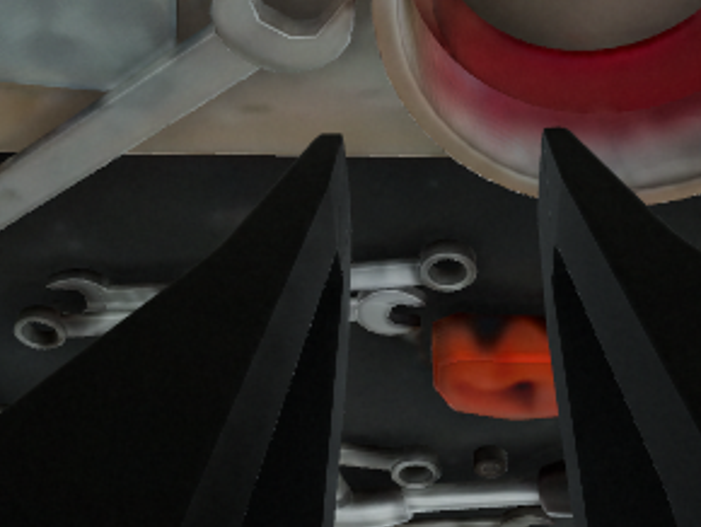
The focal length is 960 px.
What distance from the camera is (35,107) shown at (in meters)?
0.224

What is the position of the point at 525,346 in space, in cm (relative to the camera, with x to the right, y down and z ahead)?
(4.9, 2.3, 27.0)

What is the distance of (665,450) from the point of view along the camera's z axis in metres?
0.065

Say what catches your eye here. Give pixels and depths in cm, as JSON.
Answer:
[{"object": "small ratchet", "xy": [356, 516], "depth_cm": 34.3}, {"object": "large silver wrench", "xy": [35, 182], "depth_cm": 23.4}]

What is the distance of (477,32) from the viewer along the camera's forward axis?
0.632 feet

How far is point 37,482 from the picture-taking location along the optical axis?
0.057 meters

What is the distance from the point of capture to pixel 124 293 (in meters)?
0.277

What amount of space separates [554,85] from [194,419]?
0.488 feet

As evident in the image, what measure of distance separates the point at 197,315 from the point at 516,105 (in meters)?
0.119

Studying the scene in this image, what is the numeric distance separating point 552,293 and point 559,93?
0.093m

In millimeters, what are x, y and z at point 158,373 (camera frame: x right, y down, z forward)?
(-13, 7, 67)

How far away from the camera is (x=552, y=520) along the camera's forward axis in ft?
1.185

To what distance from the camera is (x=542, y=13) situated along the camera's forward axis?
0.197 meters

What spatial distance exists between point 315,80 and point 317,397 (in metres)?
0.121

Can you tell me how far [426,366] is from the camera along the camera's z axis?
304 millimetres
